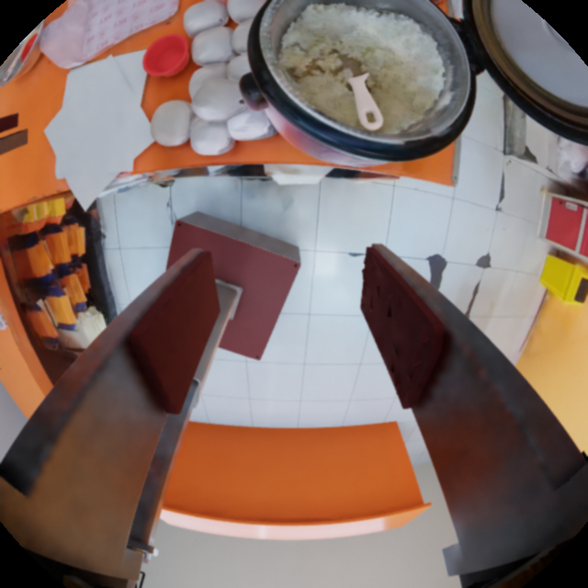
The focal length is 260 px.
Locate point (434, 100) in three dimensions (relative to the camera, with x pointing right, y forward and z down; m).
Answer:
(0.184, 0.233, -0.255)

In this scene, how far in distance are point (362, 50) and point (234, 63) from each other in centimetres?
21.1

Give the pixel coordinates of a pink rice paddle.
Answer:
(367, 106)

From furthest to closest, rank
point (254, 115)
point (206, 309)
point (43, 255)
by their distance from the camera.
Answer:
point (43, 255)
point (254, 115)
point (206, 309)

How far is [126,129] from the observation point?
353 millimetres

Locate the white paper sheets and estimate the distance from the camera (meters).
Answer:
(105, 88), 0.303 meters

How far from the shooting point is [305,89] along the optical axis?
225 mm

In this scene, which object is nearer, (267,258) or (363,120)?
(363,120)

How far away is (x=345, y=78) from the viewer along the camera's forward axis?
22.4 cm

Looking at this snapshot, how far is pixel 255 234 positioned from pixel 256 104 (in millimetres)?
998

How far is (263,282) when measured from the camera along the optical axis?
1.118 metres

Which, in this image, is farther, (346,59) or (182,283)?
(346,59)

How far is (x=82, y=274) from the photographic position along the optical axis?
120.5 centimetres

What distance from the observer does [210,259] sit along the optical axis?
7.3 cm

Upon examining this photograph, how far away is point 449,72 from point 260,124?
28.6 cm

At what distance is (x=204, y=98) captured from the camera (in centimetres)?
28.7

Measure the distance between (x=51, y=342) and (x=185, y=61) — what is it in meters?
1.557

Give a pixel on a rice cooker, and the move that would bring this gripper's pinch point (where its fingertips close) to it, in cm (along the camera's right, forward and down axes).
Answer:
(344, 147), offset (5.1, 14.3, -14.1)

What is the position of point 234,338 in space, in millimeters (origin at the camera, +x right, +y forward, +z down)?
(-297, 1249, 224)

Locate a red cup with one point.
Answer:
(156,61)

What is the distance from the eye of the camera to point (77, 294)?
3.523 feet
